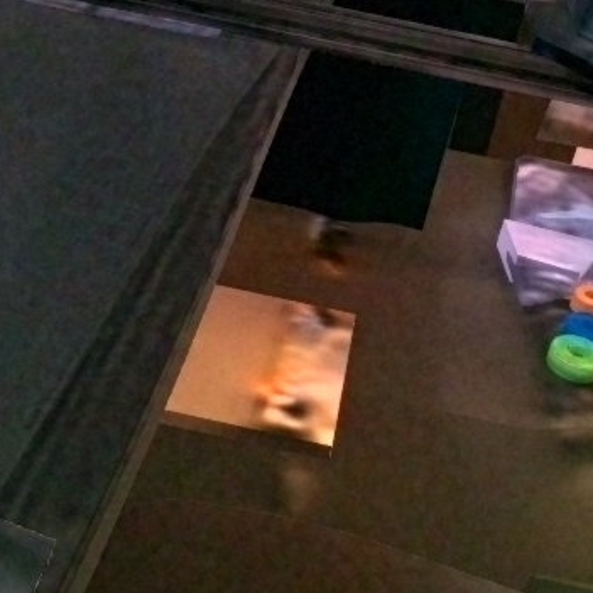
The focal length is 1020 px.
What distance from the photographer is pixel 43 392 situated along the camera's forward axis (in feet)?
0.908

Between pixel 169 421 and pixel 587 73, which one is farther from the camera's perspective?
pixel 169 421

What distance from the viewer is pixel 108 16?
0.528 metres

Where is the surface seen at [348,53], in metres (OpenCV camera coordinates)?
(0.028, -0.129, 0.534)

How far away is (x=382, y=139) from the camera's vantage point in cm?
79.5

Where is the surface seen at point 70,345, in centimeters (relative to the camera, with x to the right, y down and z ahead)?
(-6.6, 1.4, 29.6)

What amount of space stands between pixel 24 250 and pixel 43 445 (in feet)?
0.301

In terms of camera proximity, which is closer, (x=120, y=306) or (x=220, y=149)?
(x=120, y=306)

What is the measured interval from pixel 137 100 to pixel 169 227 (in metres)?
0.107

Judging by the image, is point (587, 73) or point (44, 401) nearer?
point (44, 401)

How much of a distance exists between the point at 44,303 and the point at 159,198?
0.080 m

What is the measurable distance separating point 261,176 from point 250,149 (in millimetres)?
413

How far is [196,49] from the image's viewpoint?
50.8 cm

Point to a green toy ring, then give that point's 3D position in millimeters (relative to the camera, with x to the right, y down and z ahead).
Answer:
(583, 360), at (195, 44, 694)

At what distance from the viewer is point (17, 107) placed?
421 millimetres

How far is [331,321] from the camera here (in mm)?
691

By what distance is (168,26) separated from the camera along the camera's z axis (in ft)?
1.734

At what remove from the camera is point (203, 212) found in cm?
37.5
